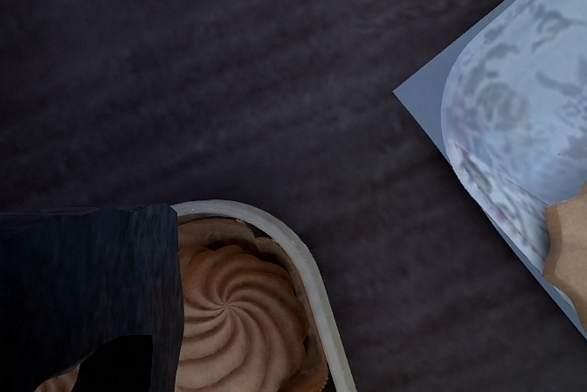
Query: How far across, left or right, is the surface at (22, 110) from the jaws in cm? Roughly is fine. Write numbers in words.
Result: Left ten centimetres
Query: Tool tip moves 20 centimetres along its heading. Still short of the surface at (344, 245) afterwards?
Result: No
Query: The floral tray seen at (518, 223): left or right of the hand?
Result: Right
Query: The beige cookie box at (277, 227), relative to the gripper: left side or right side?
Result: Left
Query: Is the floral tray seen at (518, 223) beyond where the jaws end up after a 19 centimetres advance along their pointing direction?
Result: No
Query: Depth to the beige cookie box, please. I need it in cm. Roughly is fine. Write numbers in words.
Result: Thirteen centimetres
